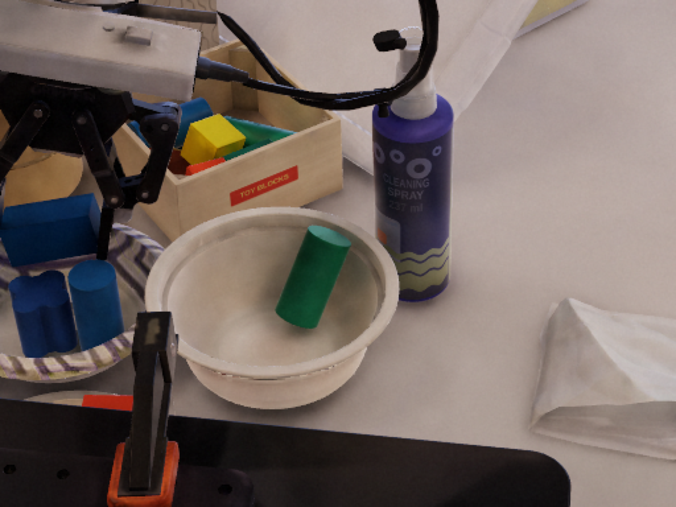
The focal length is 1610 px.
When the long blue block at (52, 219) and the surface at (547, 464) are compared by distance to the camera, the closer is the surface at (547, 464).
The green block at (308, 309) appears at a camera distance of 101 cm.
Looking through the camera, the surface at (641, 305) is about 105 cm away.
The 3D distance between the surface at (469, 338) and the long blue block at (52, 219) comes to 27 cm.
